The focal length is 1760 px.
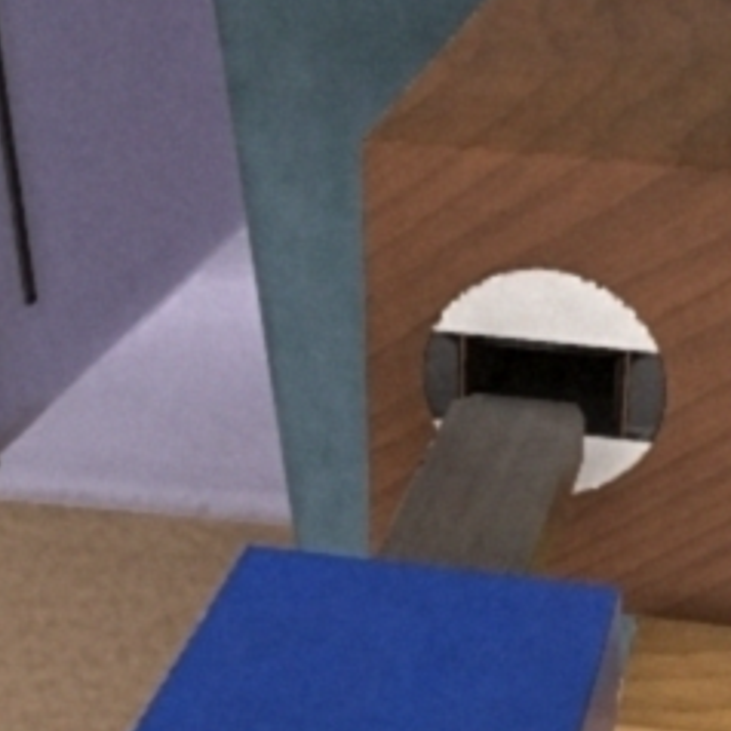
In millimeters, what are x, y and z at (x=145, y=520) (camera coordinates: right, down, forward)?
(-148, 106, 1207)

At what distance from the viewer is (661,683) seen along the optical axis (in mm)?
160

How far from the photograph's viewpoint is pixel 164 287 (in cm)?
55.5

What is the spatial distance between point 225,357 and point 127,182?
28.5 cm

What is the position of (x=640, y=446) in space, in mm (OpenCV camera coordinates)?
(25, 7, 162)

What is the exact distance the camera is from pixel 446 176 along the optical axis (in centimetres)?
15.6

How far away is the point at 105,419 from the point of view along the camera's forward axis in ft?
2.720

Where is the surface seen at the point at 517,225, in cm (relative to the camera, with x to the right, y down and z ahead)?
(1.3, -1.2, 15.6)

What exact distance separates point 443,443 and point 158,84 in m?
0.404

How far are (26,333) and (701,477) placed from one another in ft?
1.055

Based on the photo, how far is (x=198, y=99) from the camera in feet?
1.868

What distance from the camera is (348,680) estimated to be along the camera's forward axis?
0.115 meters

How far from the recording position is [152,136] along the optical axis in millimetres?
534

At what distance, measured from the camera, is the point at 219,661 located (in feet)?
0.386

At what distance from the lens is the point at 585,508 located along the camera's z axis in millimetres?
166
